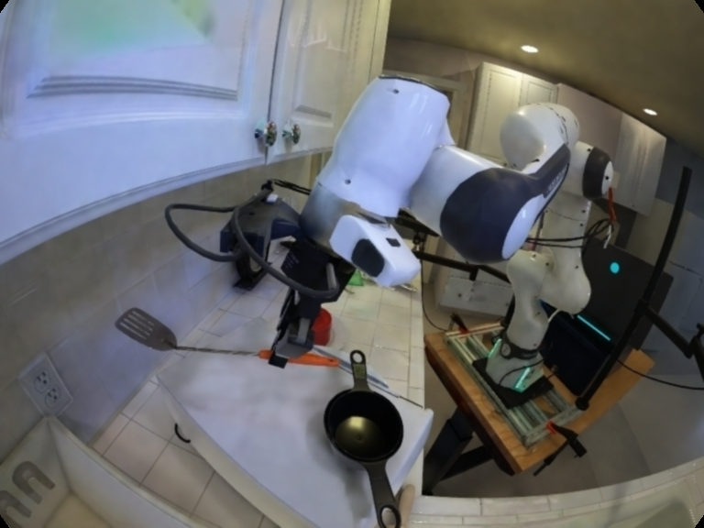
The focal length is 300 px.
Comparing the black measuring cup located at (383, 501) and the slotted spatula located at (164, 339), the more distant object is the slotted spatula.
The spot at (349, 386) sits 15.8 inches from the camera.
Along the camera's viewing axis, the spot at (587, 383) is 28.6 inches out.
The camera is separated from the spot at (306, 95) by 16.8 inches.
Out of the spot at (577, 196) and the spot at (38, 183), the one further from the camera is the spot at (577, 196).
